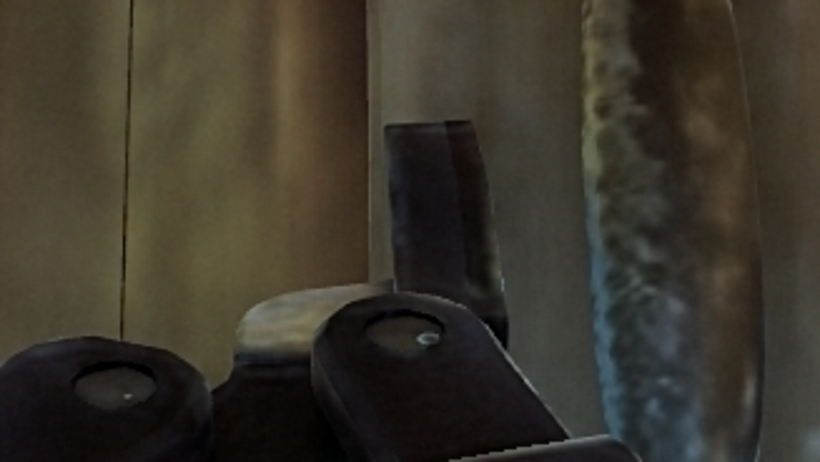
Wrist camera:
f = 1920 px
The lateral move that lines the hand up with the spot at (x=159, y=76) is 53 millimetres left.
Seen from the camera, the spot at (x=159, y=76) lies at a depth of 209 millimetres.
